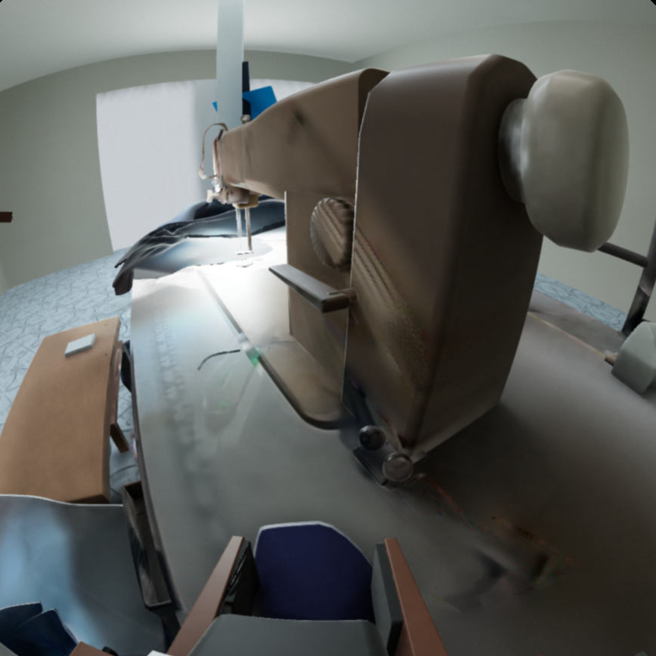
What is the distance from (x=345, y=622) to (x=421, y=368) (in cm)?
12.5

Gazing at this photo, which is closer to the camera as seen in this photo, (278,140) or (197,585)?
(197,585)

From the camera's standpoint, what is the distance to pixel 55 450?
0.42m

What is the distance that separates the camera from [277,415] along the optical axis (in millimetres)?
211

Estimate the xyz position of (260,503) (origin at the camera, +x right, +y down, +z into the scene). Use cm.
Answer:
(-3.5, 9.2, 15.1)

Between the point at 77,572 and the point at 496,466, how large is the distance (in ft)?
0.97

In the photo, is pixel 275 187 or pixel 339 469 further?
pixel 275 187

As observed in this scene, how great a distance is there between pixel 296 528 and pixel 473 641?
0.316 feet

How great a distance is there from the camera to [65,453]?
0.42 meters

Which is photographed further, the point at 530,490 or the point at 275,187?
the point at 275,187

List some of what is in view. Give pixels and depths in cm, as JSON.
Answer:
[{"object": "hand wheel", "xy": [579, 172], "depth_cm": 7.2}, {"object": "white folded fabric", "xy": [643, 369], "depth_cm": 20.0}, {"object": "reverse lever", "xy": [322, 298], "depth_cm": 17.0}, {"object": "stitch dial", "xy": [328, 212], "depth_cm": 18.1}]

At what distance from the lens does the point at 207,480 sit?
0.16m

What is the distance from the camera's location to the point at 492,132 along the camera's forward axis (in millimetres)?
100

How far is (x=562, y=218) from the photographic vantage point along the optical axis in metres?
0.09

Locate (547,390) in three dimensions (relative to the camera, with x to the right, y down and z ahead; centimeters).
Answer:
(18.5, 5.1, 22.6)

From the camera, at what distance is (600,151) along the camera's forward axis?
6.6cm

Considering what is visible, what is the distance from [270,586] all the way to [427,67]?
22.6 cm

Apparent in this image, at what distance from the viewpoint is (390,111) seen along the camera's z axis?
0.413 ft
